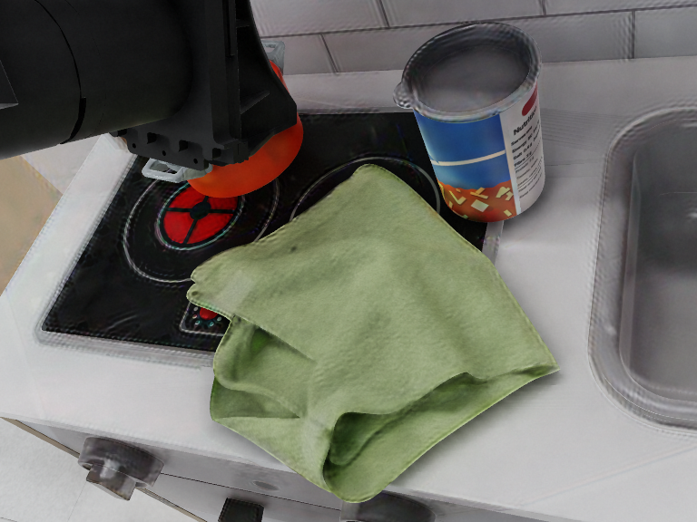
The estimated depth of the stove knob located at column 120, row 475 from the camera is 16.5 inches.
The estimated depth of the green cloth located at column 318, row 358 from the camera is 12.9 inches.
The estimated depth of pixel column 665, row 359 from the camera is 13.5 inches.
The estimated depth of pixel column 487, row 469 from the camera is 11.7 inches.
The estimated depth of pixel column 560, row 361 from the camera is 12.4 inches.
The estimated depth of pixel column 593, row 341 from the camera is 12.3 inches.
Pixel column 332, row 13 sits 17.5 inches from the camera.
